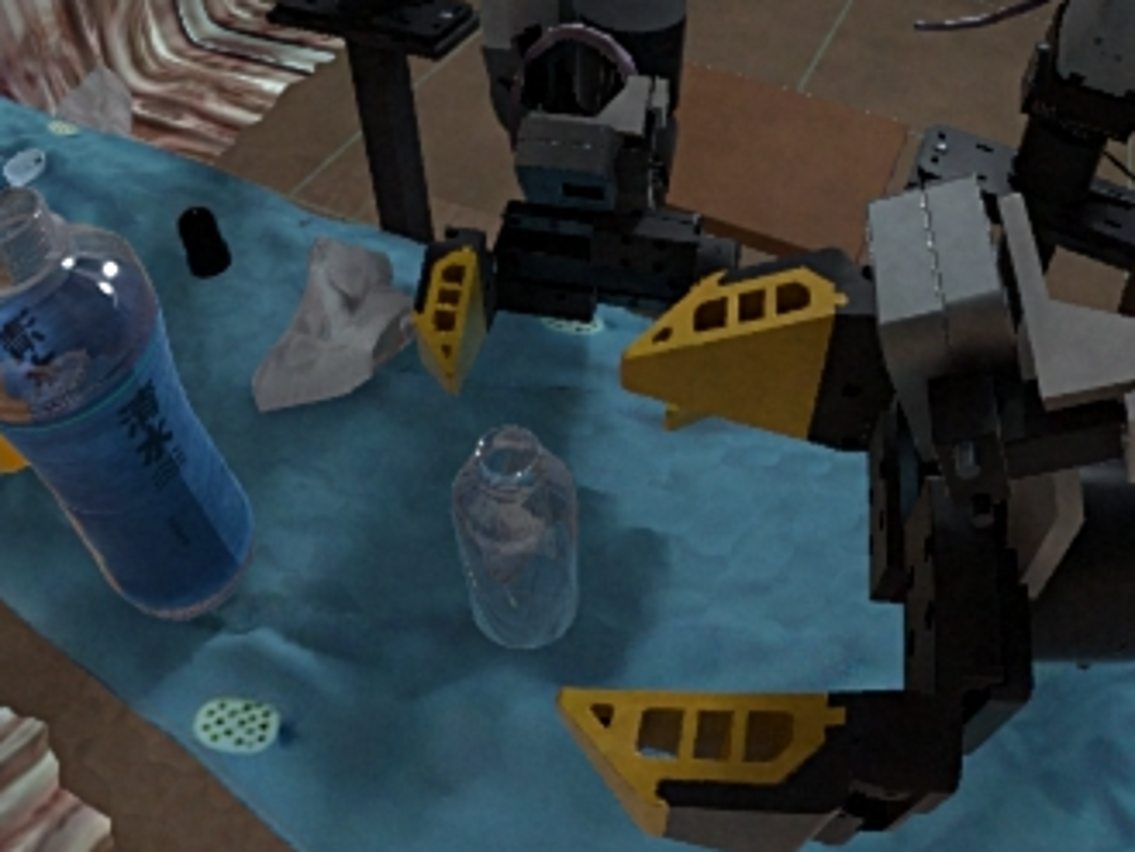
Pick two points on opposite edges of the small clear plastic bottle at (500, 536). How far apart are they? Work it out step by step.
Physical size ~ 4.8 cm
Opposite edges: (456, 536), (575, 536)
Size in pixels = 575 - 456 = 119 px
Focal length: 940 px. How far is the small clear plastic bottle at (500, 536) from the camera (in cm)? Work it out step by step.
Depth = focal length * physical size / size in pixels = 940 * 4.8 / 119 = 37.9 cm
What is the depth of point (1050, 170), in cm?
57.2
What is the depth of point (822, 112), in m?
1.05
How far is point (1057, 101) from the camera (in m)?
0.52
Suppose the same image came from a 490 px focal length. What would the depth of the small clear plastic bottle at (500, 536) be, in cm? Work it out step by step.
Depth = focal length * physical size / size in pixels = 490 * 4.8 / 119 = 19.8 cm
